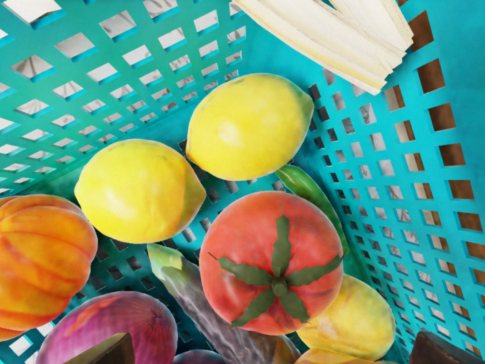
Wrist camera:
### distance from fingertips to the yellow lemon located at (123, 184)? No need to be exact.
approx 3 in

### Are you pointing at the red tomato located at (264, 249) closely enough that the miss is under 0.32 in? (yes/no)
No.

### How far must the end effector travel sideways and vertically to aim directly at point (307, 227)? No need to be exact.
1 in right and 1 in up, roughly.

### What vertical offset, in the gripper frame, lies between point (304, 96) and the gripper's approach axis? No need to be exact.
Jog 3 in up.

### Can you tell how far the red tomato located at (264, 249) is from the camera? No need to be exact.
Approximately 4 in.

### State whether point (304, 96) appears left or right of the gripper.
Confirmed: right.

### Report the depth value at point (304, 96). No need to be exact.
Roughly 4 in.

